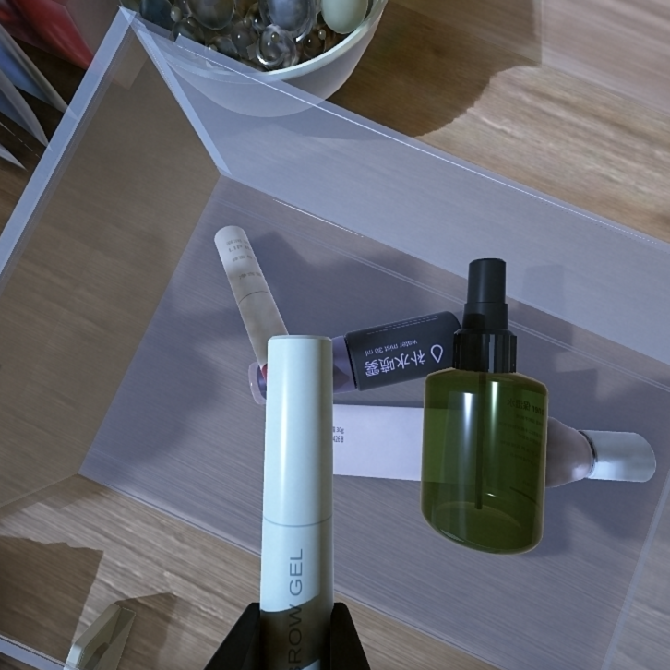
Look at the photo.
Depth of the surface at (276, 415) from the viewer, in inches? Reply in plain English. The estimated depth of the surface at (276, 415) from the camera is 2.8in.
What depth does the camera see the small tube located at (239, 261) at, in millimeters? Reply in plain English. The distance from the camera to the small tube located at (239, 261) is 150mm.
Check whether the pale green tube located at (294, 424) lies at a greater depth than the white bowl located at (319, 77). No
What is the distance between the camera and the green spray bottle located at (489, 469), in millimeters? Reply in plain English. From where the picture was taken, the green spray bottle located at (489, 469) is about 112mm away.
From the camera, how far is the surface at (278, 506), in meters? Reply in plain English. The surface at (278, 506) lies at roughly 0.069m from the camera.
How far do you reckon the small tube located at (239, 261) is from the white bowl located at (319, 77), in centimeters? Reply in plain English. From the small tube located at (239, 261) to the white bowl located at (319, 77) it is 7.8cm.
